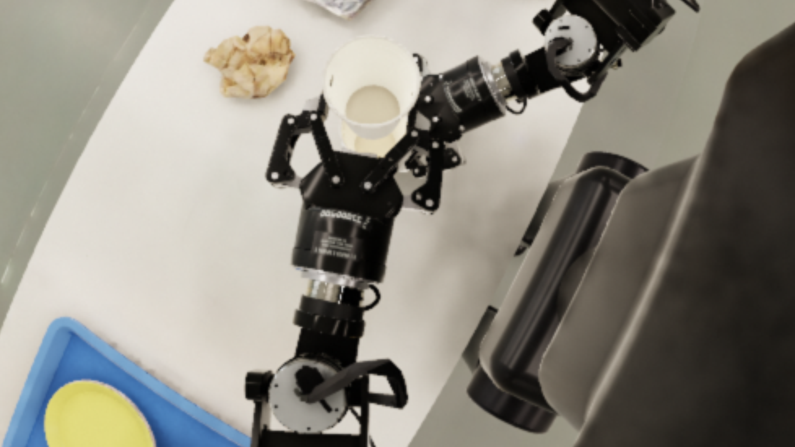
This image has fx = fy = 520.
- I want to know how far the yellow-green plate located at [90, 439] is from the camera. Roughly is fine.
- Approximately 59 centimeters.
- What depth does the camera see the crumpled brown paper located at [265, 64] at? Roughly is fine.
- Approximately 66 centimeters.
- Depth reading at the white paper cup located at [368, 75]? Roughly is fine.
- Approximately 49 centimeters.
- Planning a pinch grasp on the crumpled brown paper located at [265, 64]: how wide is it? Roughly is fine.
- Approximately 11 centimeters.
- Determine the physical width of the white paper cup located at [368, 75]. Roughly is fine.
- Approximately 8 centimeters.
